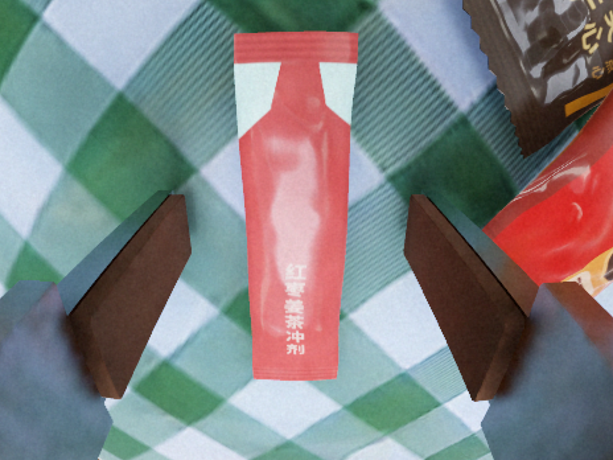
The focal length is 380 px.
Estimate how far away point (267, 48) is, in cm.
7.1
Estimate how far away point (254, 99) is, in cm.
7.4
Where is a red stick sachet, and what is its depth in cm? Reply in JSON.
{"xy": [307, 131], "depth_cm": 7.6}
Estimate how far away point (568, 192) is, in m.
0.063
